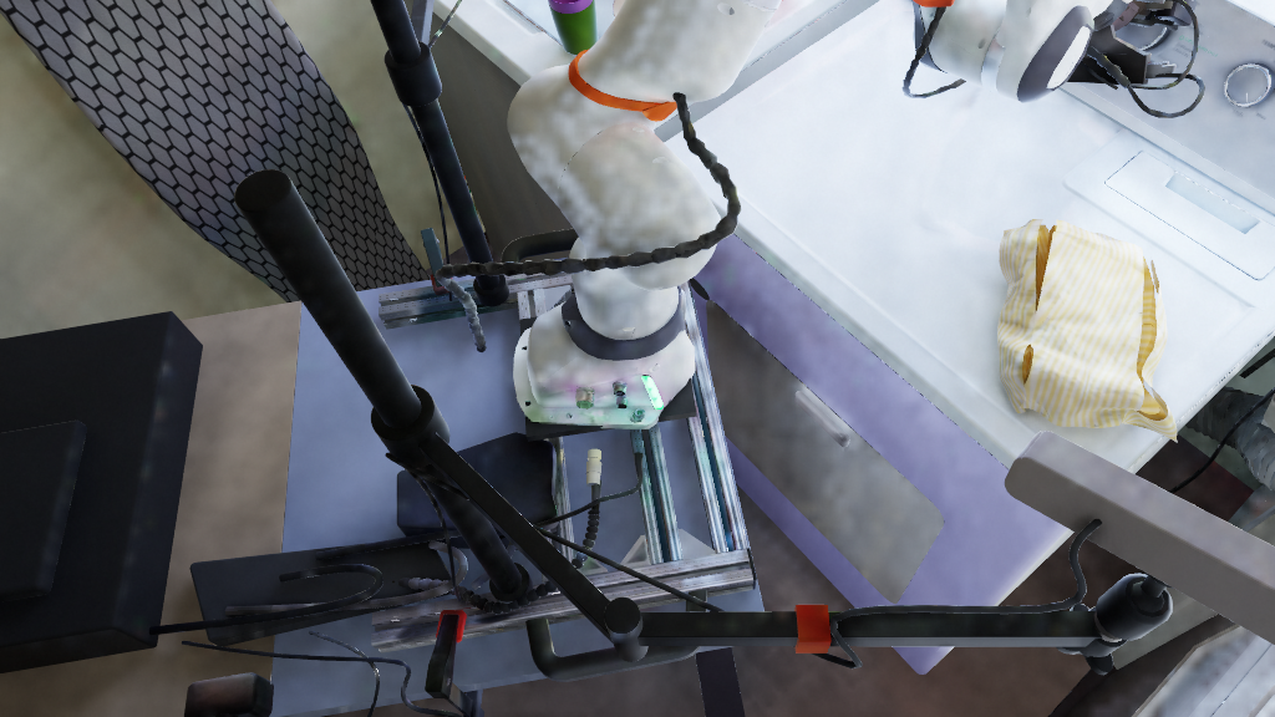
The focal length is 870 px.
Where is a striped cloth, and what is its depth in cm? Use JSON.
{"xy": [1050, 337], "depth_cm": 98.8}
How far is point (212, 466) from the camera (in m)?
1.164
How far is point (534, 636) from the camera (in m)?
0.976
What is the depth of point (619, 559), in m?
1.050
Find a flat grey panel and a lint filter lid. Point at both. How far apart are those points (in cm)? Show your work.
Flat grey panel: pixel (828, 482), depth ≈ 147.7 cm
Lint filter lid: pixel (1237, 227), depth ≈ 112.9 cm
Offset in the image plane ≈ 59.1 cm
Depth offset = 147.7 - 112.9 = 34.8 cm
Distance = √(offset in the image plane² + depth offset²) = √(59.1² + 34.8²) = 68.6 cm
